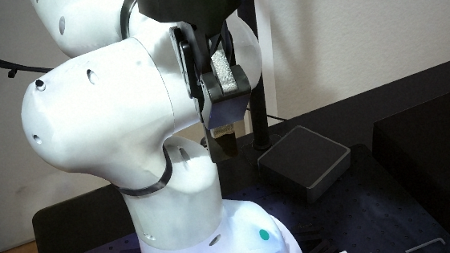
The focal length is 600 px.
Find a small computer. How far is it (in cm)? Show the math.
Location: (297, 174)
Endpoints: (272, 145), (336, 180)
Span in pixels = √((336 − 272)² + (180 − 145)²) = 73 px
Physical span ≈ 12.4 cm
Distance = focal length × physical span ÷ span in pixels = 600 × 12.4 ÷ 73 = 101.9 cm
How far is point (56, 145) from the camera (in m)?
0.538
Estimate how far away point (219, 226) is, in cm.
71.3
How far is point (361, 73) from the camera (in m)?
1.908
